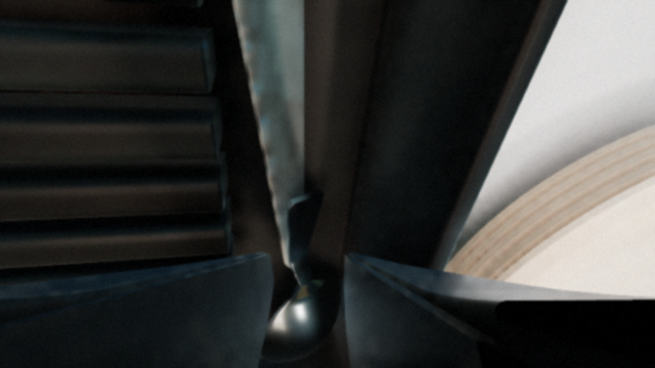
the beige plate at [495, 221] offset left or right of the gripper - 66 millimetres right.
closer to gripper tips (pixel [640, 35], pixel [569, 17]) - Pixel [569, 17].
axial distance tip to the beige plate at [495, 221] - 31 millimetres.
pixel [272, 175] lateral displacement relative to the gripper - 8 millimetres left.
